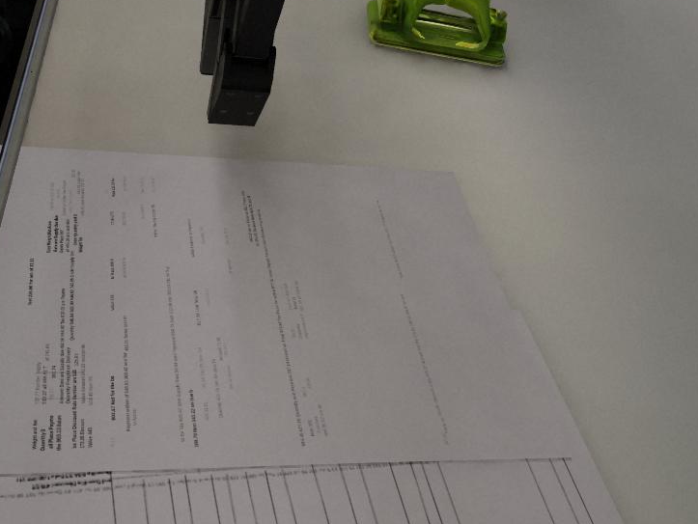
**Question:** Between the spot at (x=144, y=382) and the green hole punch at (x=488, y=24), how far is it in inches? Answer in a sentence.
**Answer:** The green hole punch at (x=488, y=24) and the spot at (x=144, y=382) sit about 15.4 inches from each other.

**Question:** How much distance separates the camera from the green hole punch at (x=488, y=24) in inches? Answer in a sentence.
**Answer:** From the viewpoint of this photo, the green hole punch at (x=488, y=24) is 26.7 inches away.

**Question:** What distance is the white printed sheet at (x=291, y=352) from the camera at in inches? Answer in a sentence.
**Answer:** The depth at the white printed sheet at (x=291, y=352) is 17.8 inches.

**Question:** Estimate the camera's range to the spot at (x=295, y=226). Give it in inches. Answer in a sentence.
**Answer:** Along the camera's viewing axis, the spot at (x=295, y=226) is 20.5 inches out.

